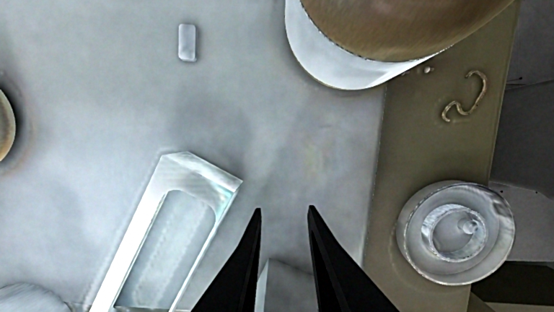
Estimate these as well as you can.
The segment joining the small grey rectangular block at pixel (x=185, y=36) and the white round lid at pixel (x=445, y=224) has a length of 39 centimetres.
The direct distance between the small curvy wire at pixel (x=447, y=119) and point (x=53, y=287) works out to 57 centimetres.
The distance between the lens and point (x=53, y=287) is 24 centimetres.
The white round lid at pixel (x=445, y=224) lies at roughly 22 centimetres from the camera.
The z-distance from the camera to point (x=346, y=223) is 22 centimetres.
